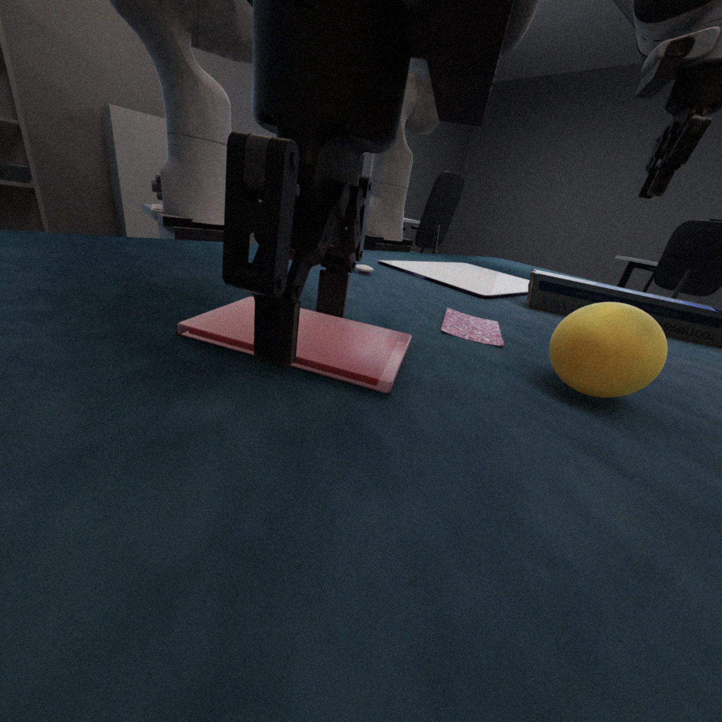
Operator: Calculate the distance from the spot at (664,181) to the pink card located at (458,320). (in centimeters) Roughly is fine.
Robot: 52
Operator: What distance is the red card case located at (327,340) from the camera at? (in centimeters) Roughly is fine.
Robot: 21
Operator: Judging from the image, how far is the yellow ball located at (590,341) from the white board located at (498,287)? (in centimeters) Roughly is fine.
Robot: 36
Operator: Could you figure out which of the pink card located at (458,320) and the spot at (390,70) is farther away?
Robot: pink card located at (458,320)
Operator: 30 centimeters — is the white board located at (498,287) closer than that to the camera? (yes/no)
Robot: no
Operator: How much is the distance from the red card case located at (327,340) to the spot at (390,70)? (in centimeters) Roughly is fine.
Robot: 14
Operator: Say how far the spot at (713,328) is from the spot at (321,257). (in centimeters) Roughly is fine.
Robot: 52
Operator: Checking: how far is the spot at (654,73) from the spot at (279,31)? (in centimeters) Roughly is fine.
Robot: 67
